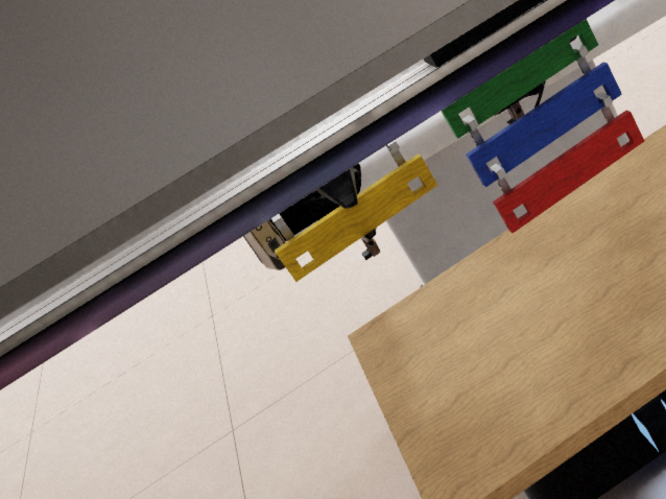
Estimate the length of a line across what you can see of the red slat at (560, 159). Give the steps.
Actual size: about 16.1 cm
Edge pixels: (494, 204), (631, 112)
Size in the image = sqrt((631 - 494)^2 + (204 - 112)^2) = 165 px
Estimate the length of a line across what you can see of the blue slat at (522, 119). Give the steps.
Actual size: about 16.1 cm
Edge pixels: (467, 157), (607, 62)
Size in the image = sqrt((607 - 467)^2 + (157 - 62)^2) = 169 px
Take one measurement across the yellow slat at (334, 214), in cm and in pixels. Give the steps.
Actual size: about 15.9 cm
Edge pixels: (277, 254), (421, 156)
Size in the image = sqrt((421 - 277)^2 + (254 - 156)^2) = 174 px
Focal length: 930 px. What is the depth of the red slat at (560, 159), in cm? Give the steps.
Distance = focal length * actual size / size in the image = 930 * 16.1 / 165 = 90.7 cm
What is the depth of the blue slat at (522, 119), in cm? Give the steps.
Distance = focal length * actual size / size in the image = 930 * 16.1 / 169 = 88.6 cm
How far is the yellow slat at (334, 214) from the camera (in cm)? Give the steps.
Distance = focal length * actual size / size in the image = 930 * 15.9 / 174 = 85.0 cm
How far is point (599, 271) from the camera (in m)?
1.00
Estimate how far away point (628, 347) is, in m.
0.89
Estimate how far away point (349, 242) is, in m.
0.87
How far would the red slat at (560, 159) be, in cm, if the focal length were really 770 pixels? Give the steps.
Distance = focal length * actual size / size in the image = 770 * 16.1 / 165 = 75.1 cm
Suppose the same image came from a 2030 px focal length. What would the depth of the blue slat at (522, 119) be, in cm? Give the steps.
Distance = focal length * actual size / size in the image = 2030 * 16.1 / 169 = 193.4 cm
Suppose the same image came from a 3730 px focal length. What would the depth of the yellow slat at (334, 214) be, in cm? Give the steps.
Distance = focal length * actual size / size in the image = 3730 * 15.9 / 174 = 340.8 cm
